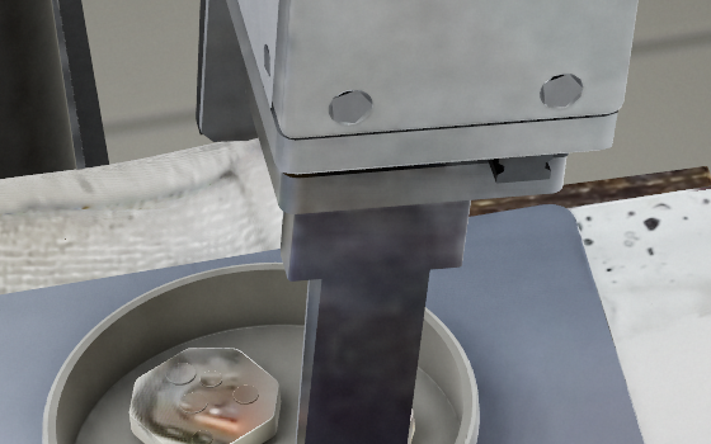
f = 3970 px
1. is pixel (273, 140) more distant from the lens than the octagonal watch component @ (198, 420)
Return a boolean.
False
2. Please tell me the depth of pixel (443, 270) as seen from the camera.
The depth at pixel (443, 270) is 66.2 centimeters.
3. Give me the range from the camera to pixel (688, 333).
The camera is separated from pixel (688, 333) by 65.0 centimeters.
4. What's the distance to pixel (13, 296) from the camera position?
Pixel (13, 296) lies at roughly 66.5 centimeters from the camera.
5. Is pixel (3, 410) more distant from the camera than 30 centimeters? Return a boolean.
True
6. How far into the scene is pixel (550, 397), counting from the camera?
The picture puts pixel (550, 397) at a depth of 63.8 centimeters.
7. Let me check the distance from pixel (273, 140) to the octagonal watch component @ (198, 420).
A string stretched from pixel (273, 140) to the octagonal watch component @ (198, 420) would measure 14.4 centimeters.
